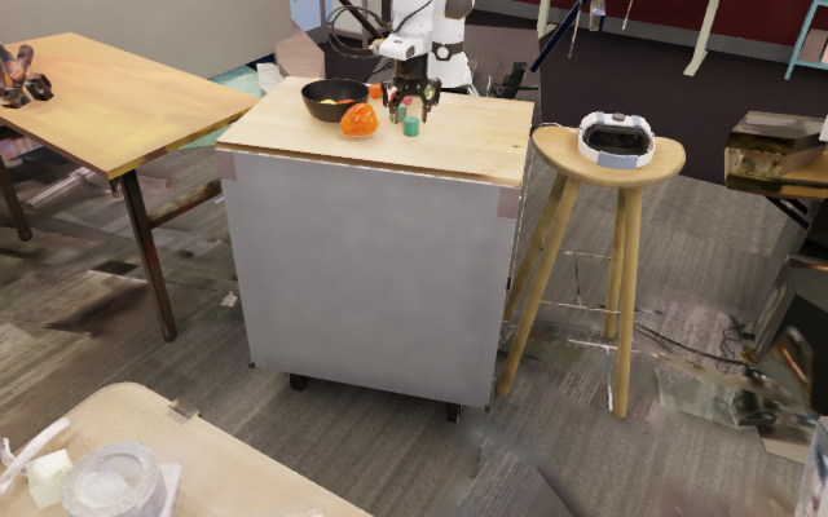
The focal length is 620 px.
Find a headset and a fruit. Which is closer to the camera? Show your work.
Headset: pixel (608, 133), depth ≈ 168.4 cm
Fruit: pixel (368, 124), depth ≈ 144.3 cm
Compare the depths: 144.3 < 168.4
Closer: fruit
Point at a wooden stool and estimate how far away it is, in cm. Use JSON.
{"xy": [547, 142], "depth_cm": 171.9}
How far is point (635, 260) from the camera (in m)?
1.76
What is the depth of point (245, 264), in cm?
164.1
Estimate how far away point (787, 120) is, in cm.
187.9
